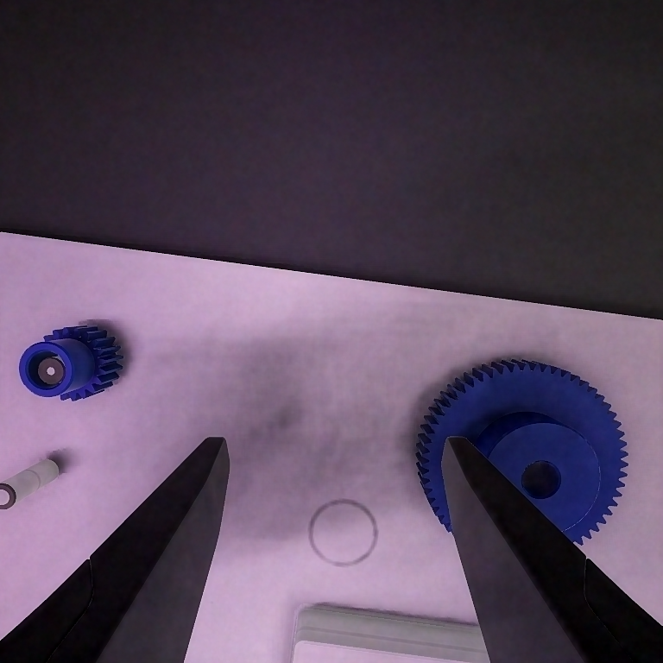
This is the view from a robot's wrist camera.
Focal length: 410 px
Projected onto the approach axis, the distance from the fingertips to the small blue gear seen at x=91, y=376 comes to 2.9 centimetres.
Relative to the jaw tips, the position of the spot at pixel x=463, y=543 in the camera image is lower.
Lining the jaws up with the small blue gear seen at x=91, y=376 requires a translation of 7.3 centimetres to the left and 0.0 centimetres up.
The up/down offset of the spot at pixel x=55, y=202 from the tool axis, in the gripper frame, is 4.2 centimetres up.
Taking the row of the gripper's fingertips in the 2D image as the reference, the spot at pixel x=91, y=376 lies above it.
